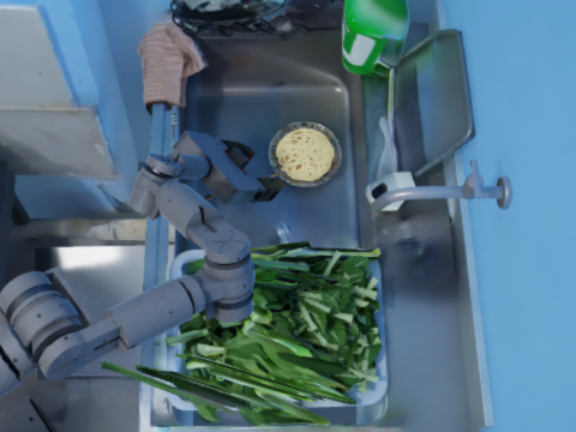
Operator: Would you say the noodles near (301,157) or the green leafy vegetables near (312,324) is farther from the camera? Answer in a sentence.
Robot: It would be the noodles.
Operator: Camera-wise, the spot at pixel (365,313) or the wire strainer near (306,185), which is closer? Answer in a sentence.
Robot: The spot at pixel (365,313) is nearer the lens.
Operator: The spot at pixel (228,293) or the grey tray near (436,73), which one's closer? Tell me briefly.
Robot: Should be the spot at pixel (228,293).
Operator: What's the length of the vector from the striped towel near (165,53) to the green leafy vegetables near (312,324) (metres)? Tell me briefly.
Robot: About 0.76 m apart.
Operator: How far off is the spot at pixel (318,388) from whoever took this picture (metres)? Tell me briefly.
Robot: 1.70 m from the camera.
